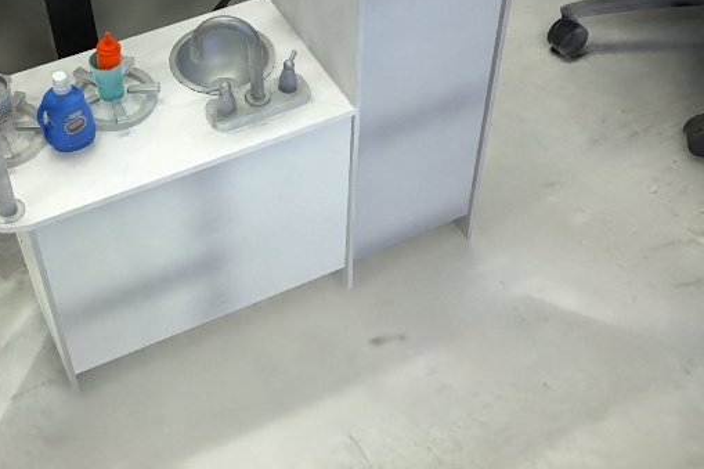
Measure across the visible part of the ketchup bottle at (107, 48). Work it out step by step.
Physical size ≈ 5.2 cm
Endpoints: (106, 33), (110, 69)
Size in pixels = √((110 − 106)² + (69 − 33)²) = 36 px
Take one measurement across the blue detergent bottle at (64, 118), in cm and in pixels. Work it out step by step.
Physical size ≈ 7.4 cm
Endpoints: (41, 129), (90, 107)
Size in pixels = √((90 − 41)² + (129 − 107)²) = 54 px
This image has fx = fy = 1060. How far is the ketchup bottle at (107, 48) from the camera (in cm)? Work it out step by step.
Depth = focal length × physical size / size in pixels = 1060 × 5.2 / 36 = 153.1 cm
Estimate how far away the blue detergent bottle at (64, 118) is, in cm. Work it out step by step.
Depth = focal length × physical size / size in pixels = 1060 × 7.4 / 54 = 145.3 cm
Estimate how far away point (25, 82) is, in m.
1.608
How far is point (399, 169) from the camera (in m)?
1.718
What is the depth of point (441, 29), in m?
1.537
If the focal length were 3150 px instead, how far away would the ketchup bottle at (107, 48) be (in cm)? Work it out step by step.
Depth = focal length × physical size / size in pixels = 3150 × 5.2 / 36 = 455.0 cm
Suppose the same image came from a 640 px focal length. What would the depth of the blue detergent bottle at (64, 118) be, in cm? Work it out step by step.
Depth = focal length × physical size / size in pixels = 640 × 7.4 / 54 = 87.7 cm
